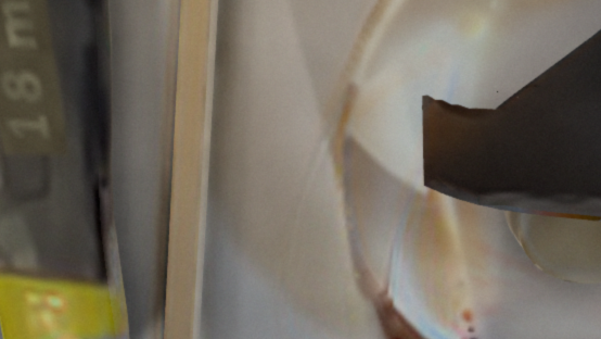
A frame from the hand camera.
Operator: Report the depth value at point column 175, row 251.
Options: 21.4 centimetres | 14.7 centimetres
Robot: 21.4 centimetres
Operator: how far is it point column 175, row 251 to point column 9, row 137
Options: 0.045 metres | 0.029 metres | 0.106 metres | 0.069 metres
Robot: 0.045 metres
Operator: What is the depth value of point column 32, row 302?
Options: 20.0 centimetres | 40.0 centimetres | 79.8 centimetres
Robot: 20.0 centimetres
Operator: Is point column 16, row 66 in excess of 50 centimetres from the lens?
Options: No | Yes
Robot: No
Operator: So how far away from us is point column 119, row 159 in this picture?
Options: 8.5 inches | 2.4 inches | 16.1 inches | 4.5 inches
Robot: 8.5 inches
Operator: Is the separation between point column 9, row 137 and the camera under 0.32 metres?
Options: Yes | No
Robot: Yes
